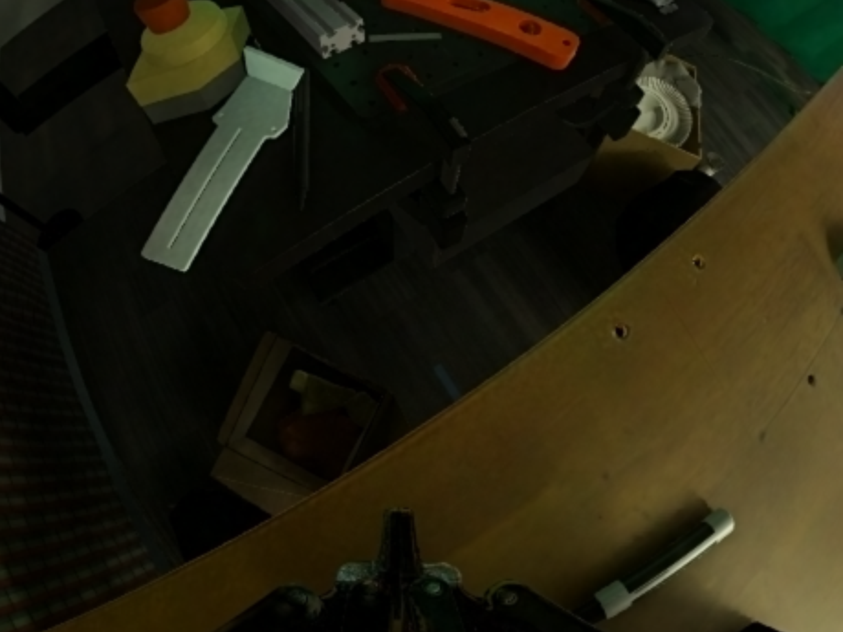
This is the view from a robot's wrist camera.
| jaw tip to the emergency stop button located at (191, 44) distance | 323 mm |
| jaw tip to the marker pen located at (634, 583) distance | 145 mm |
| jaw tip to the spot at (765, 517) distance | 251 mm |
